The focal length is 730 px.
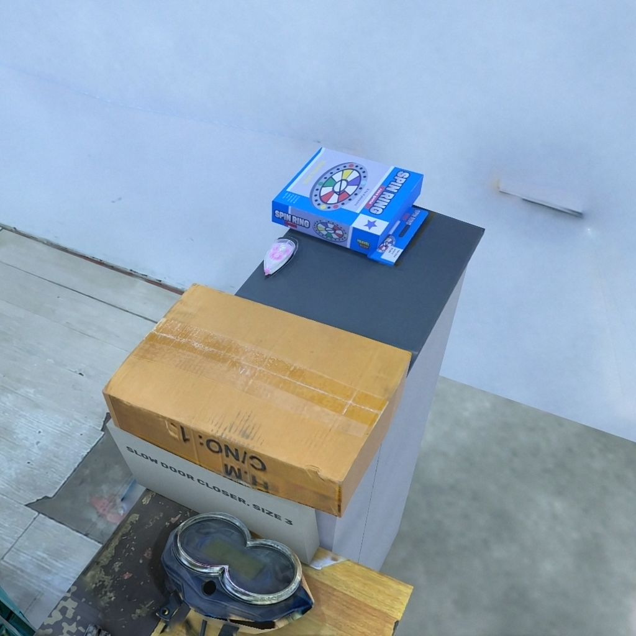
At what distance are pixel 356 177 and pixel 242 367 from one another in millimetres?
521

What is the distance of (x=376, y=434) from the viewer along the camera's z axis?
99.8cm

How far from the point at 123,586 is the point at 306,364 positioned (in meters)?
0.442

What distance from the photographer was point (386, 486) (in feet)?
4.963

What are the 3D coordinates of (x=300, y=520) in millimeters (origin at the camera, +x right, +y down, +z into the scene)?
(-24, 284, 1023)

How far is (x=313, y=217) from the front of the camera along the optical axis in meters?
1.288

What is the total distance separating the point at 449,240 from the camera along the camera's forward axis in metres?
1.327

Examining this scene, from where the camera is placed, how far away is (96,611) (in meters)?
1.070

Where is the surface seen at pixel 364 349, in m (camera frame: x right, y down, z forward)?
(0.067, 0.046, 1.057)

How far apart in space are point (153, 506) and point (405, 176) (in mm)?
747

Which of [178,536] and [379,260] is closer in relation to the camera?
[178,536]

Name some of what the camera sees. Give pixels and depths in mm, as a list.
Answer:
- pink correction tape (277, 252): 1255 mm
- blue game box (379, 229): 1264 mm
- big cardboard box (300, 383): 1003 mm

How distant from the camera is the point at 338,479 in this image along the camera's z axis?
35.07 inches

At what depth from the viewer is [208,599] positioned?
0.986 metres

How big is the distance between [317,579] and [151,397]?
0.394m

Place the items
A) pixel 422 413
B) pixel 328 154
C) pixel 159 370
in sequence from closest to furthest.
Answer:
pixel 159 370, pixel 328 154, pixel 422 413

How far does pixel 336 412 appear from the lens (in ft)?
3.201

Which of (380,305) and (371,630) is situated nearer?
(371,630)
